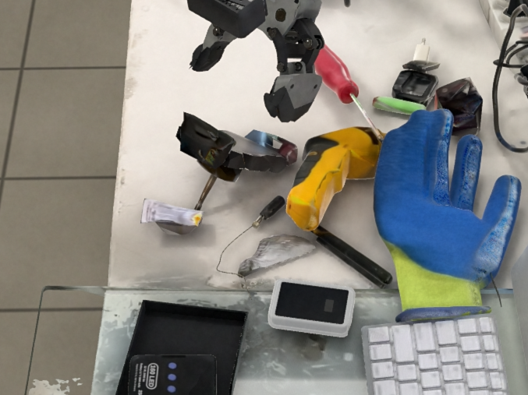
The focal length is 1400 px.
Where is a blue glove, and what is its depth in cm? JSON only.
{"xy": [432, 272], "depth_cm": 125.0}
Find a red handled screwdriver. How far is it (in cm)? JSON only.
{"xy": [327, 59], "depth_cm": 146.3}
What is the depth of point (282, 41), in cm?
127.6
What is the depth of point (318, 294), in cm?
124.0
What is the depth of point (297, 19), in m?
1.28
